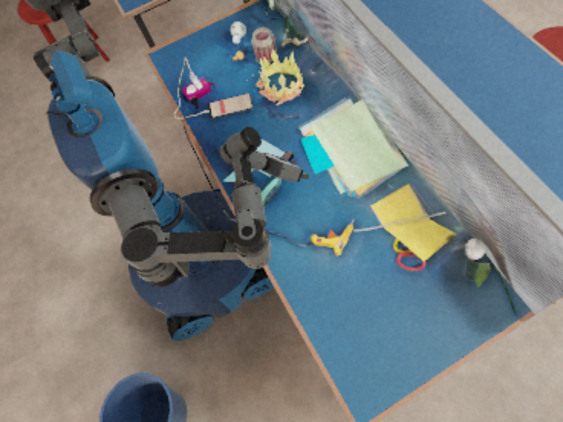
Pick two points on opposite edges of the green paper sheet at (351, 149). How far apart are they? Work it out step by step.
Real size ≈ 21.2 cm
Edge pixels: (332, 162), (384, 130)
Size in pixels = √((384 − 332)² + (162 − 130)²) = 61 px
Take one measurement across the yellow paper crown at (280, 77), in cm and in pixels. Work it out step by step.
Real size ≈ 15.7 cm
Edge pixels: (260, 75), (302, 80)
Size in pixels = √((302 − 260)² + (80 − 75)²) = 42 px
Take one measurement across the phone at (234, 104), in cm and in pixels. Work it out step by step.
Real size ≈ 15.6 cm
Edge pixels: (209, 111), (250, 101)
Size in pixels = √((250 − 209)² + (111 − 101)²) = 42 px
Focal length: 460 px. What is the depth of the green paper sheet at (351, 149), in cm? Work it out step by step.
Distance = focal length × real size / size in pixels = 460 × 21.2 / 61 = 159.9 cm
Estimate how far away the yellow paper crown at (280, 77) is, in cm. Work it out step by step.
Distance = focal length × real size / size in pixels = 460 × 15.7 / 42 = 172.0 cm
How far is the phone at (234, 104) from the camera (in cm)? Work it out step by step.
Distance = focal length × real size / size in pixels = 460 × 15.6 / 42 = 170.9 cm
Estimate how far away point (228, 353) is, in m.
2.03
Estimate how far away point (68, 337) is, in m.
2.14
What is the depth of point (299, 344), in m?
2.02
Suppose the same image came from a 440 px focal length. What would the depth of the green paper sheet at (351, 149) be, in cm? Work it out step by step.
Distance = focal length × real size / size in pixels = 440 × 21.2 / 61 = 152.9 cm
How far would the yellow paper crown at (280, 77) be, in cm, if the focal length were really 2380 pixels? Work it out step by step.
Distance = focal length × real size / size in pixels = 2380 × 15.7 / 42 = 889.7 cm
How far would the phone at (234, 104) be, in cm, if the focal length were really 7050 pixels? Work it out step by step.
Distance = focal length × real size / size in pixels = 7050 × 15.6 / 42 = 2618.6 cm
